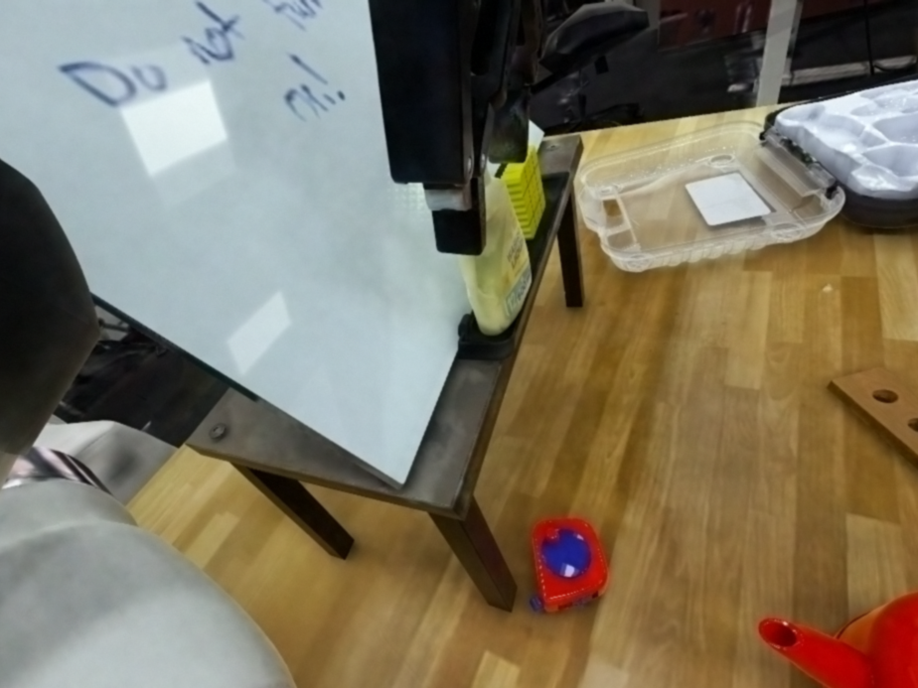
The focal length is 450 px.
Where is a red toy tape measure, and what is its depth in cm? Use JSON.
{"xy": [581, 566], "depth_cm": 32.0}
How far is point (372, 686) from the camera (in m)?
0.338
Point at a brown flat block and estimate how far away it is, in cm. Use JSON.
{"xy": [860, 390], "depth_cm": 36.0}
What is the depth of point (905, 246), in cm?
45.4
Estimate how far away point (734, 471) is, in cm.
35.9
